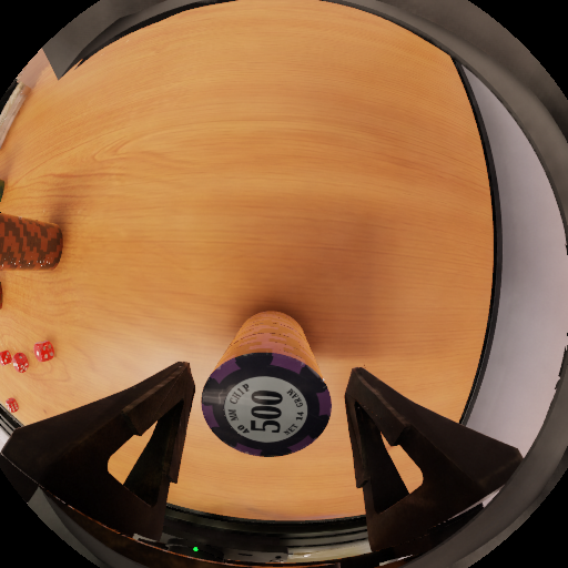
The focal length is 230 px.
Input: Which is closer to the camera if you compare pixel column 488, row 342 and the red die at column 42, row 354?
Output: the red die at column 42, row 354
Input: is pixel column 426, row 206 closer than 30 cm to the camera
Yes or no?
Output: yes
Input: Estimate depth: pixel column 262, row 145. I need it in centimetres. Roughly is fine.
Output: 12 cm
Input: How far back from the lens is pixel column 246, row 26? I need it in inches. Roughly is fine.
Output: 5 in
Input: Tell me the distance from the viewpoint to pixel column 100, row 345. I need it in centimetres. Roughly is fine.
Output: 13 cm
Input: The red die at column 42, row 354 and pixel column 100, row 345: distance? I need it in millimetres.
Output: 71 mm
